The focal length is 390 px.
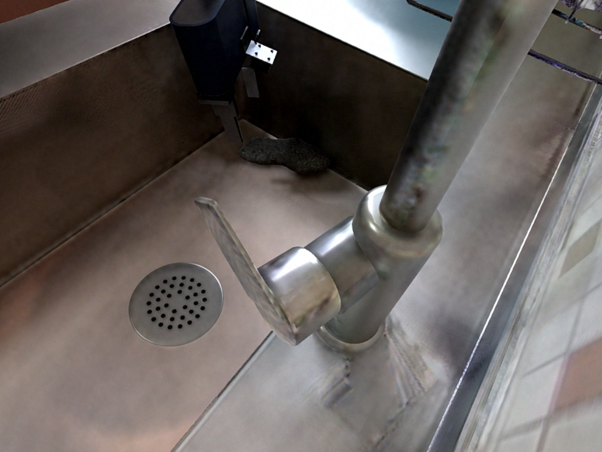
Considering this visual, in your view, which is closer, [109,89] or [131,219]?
[109,89]

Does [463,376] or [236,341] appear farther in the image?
[236,341]

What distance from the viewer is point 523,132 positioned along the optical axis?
1.397ft

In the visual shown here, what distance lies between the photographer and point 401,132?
532mm

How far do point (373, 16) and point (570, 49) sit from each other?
283 millimetres

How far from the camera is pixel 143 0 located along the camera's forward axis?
51.5 centimetres

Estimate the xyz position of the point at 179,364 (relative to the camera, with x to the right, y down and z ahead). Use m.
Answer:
(-0.137, 0.156, 0.441)

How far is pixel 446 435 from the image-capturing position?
8.78 inches

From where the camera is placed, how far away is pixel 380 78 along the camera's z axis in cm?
50.3

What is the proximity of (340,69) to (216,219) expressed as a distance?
445 mm

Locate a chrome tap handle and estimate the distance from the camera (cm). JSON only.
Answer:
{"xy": [293, 290], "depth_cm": 16.6}

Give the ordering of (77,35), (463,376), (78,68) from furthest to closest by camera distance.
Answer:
(77,35)
(78,68)
(463,376)

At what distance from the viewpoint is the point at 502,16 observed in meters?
0.101

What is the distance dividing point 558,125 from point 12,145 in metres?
0.593

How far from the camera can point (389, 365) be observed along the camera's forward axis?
0.260 m

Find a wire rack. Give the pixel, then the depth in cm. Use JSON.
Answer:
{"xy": [592, 80], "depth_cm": 27.5}

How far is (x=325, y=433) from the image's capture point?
9.15 inches

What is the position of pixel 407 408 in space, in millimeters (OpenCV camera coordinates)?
(67, 114, 245)

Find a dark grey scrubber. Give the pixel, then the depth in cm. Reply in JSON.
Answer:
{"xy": [259, 149], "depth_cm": 62.4}

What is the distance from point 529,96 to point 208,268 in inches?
17.79
